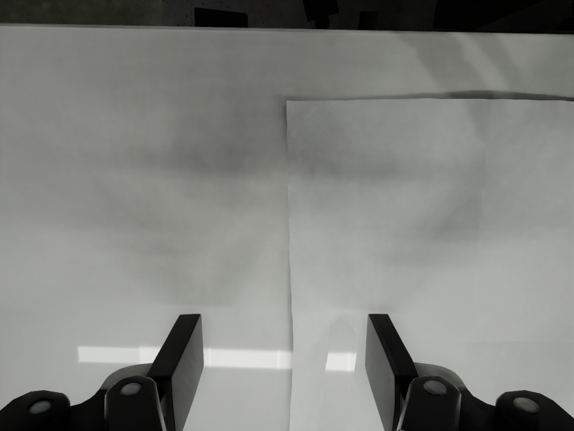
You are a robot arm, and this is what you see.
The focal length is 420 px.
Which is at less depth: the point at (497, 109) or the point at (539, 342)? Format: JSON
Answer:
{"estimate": "point at (497, 109)"}
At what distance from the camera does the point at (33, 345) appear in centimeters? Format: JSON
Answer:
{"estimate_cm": 17.0}
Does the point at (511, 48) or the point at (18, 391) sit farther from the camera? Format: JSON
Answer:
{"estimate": "point at (18, 391)"}
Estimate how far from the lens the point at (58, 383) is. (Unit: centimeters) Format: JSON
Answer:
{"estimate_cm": 17.4}
